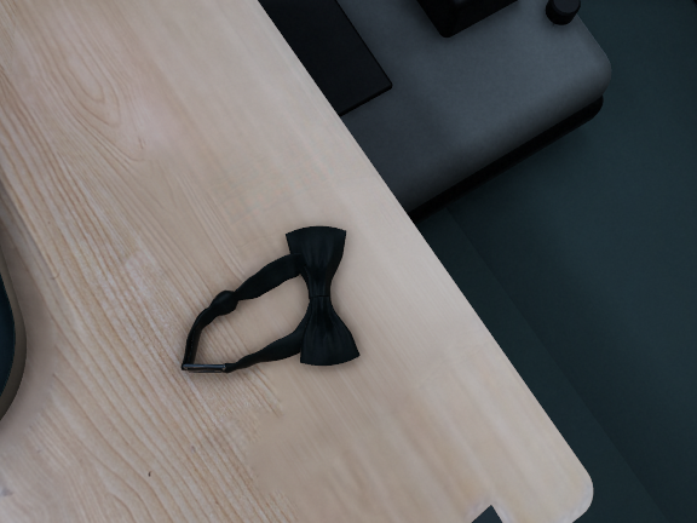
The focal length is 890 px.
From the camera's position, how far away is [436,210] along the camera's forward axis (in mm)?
1195

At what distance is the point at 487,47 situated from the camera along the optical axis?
1.137 meters

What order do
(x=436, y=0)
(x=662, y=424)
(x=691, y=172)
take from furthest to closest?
(x=691, y=172) → (x=662, y=424) → (x=436, y=0)

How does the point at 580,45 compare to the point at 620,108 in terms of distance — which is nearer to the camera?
the point at 580,45

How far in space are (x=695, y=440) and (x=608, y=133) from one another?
18.69 inches

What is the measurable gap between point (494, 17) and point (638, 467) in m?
0.654

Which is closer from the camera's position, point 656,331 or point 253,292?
point 253,292

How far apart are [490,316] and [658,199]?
327 millimetres

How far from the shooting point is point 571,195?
51.95 inches

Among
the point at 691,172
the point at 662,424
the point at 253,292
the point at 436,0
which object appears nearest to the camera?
the point at 253,292

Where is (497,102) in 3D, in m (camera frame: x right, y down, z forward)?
(0.190, -0.203, 1.120)

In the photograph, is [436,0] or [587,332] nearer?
[436,0]

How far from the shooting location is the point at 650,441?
1243 millimetres

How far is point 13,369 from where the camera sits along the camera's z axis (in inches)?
21.96

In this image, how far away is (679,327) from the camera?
1.286 m

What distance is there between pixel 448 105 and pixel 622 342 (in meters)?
0.446

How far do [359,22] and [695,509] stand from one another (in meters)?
0.814

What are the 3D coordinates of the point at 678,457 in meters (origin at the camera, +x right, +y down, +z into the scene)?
(0.470, 0.279, 1.241)

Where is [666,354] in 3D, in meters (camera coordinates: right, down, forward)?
(0.465, 0.136, 1.275)

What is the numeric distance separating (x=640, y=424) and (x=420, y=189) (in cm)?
48.4

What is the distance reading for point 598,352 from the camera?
4.156ft

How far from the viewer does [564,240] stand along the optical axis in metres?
1.302

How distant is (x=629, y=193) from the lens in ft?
4.358
